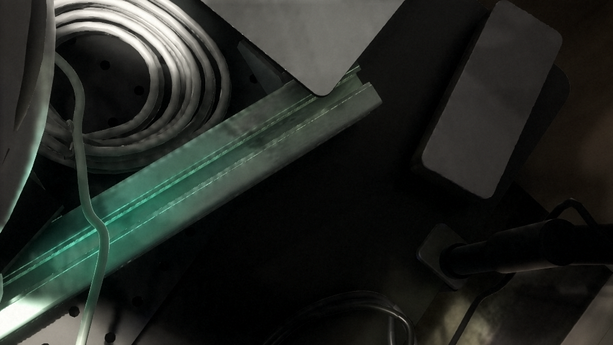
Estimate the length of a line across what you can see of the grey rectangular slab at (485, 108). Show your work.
True size ≈ 13.3 cm
Opposite edges: (445, 191), (532, 15)
Apparent size = sqrt((532 - 445)^2 + (191 - 15)^2) = 196 px
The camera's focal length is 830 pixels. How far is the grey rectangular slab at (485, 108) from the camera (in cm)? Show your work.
Distance from the camera = focal length * true size / apparent size = 830 * 13.3 / 196 = 56.3 cm
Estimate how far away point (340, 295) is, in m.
0.514
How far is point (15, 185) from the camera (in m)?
0.113
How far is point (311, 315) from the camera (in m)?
0.508
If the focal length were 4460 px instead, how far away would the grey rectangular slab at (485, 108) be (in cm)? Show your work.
Distance from the camera = focal length * true size / apparent size = 4460 * 13.3 / 196 = 302.6 cm
